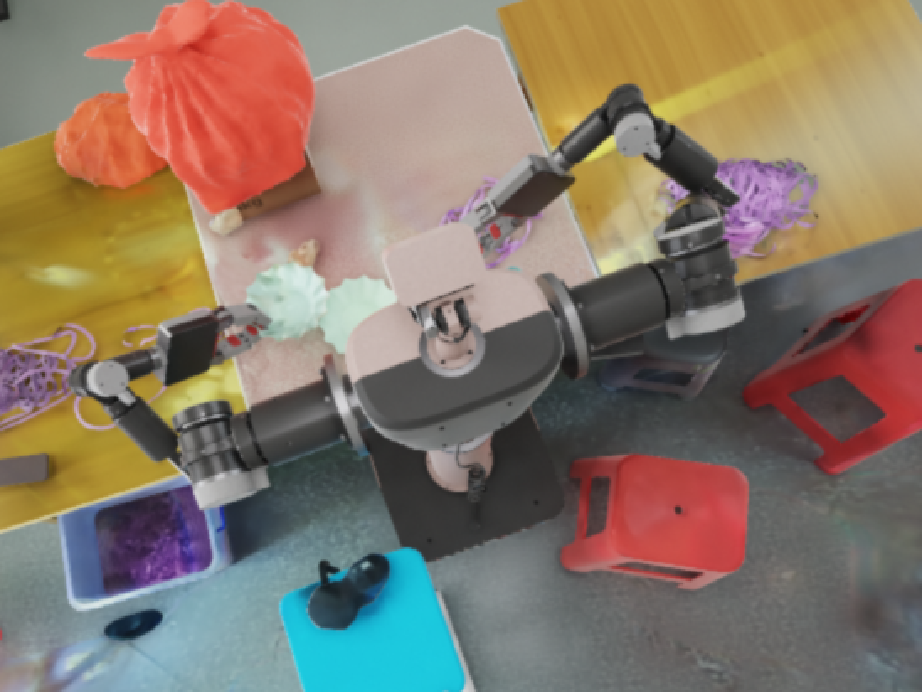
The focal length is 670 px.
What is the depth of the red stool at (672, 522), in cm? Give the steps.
Physical size ≈ 43.8 cm
Edges: (578, 510), (746, 532)
Size in the image = √((746 - 578)² + (532 - 510)²) = 169 px
Depth = focal length · physical size / size in the image = 670 · 43.8 / 169 = 173.6 cm
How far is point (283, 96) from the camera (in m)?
1.339
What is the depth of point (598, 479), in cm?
212.9
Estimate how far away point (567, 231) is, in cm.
151.8
